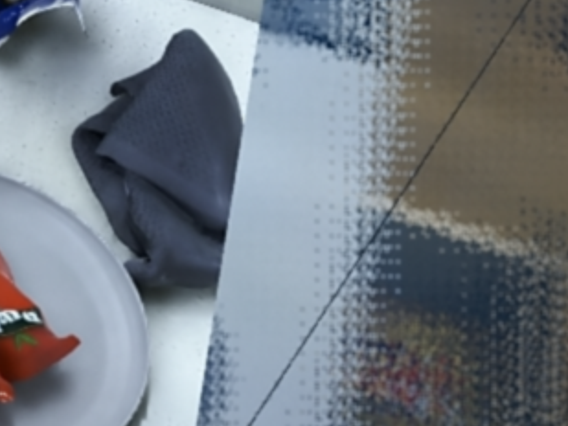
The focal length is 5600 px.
Input: whats closer to the camera point (511,358) or the dark grey cloth @ (142,186)
Output: point (511,358)
Input: Please report how much more distance separates the camera from point (133,353) than from point (329,357).
Output: ~1.01 metres
Input: From point (329,357), how far is point (111,307)?
Output: ~1.04 metres
Input: Estimate the camera's range to point (111,307).
Output: ~4.04 metres
Input: please estimate depth for point (379,63)
Output: ~3.13 metres
Input: How far is point (414,32) from where the picture was taken?
Output: ~3.07 metres
Input: If I'm looking through this camera, how far away is point (295,109)?
Output: ~3.30 metres
